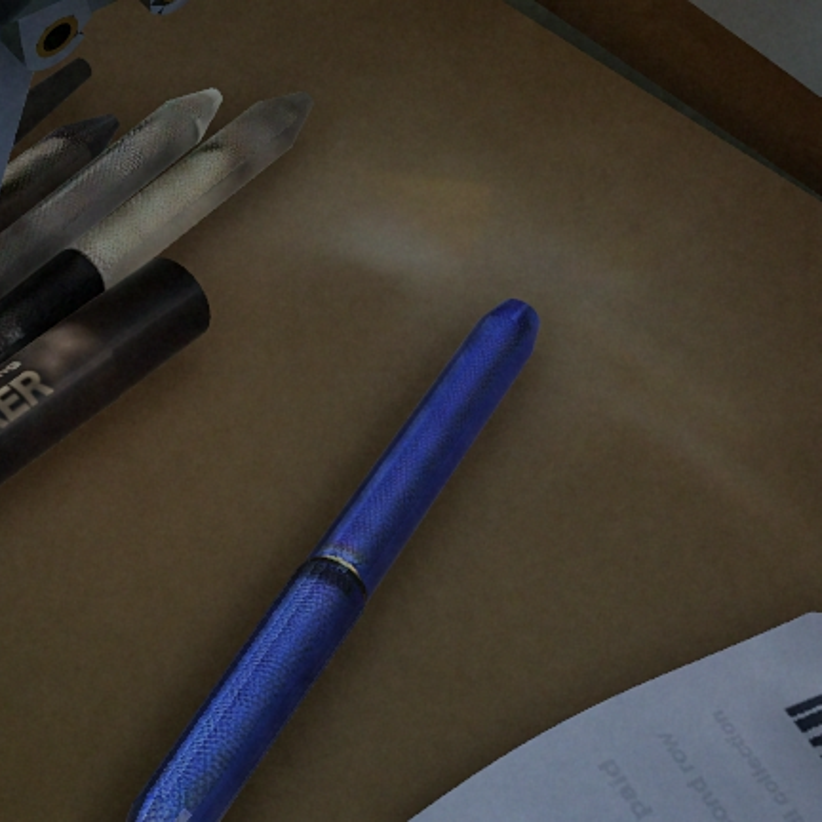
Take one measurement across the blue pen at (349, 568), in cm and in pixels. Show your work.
True size ≈ 1.1 cm
Edge pixels: (315, 545), (376, 587)
Size in pixels = √((376 − 315)² + (587 − 545)²) = 74 px
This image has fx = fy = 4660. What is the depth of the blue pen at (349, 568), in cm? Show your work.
Depth = focal length × true size / size in pixels = 4660 × 1.1 / 74 = 69.3 cm
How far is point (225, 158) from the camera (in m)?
0.763
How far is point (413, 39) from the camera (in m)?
0.807
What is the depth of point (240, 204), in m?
0.773
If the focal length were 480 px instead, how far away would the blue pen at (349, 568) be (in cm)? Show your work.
Depth = focal length × true size / size in pixels = 480 × 1.1 / 74 = 7.1 cm
